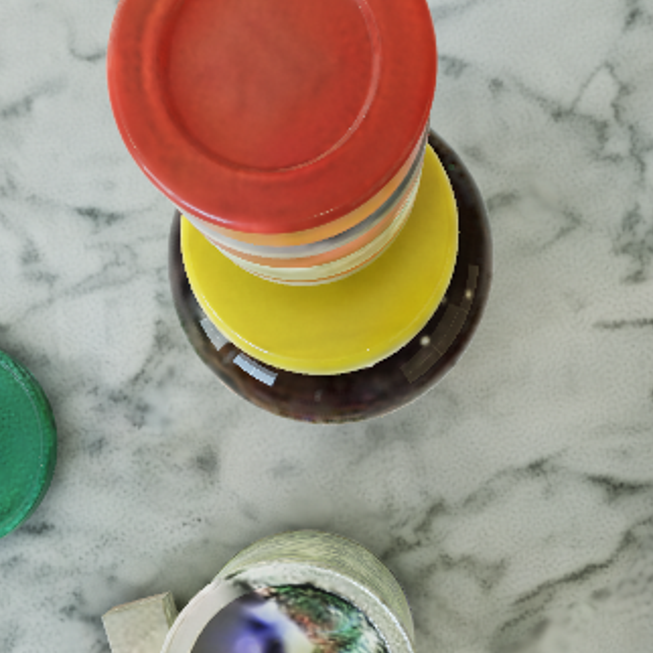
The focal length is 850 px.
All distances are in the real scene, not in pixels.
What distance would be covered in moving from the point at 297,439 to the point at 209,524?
4.8 centimetres

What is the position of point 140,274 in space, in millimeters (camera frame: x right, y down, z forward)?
(-72, -19, 335)

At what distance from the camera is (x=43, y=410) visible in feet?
1.068

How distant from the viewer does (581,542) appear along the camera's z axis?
31.6 cm

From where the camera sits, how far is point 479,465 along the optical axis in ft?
1.053

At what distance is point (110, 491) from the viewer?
1.080ft

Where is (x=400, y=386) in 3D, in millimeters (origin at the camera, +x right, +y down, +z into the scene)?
(17, 14, 196)

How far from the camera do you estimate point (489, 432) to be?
0.322 meters

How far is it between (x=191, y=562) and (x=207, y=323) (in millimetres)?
160

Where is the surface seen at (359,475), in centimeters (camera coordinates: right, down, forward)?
(1.3, 5.8, 32.4)

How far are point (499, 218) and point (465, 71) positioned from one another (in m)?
0.056

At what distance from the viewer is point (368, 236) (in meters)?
0.138

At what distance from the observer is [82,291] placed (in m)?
0.336

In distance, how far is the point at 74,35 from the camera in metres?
0.344

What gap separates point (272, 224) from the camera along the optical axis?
115 millimetres
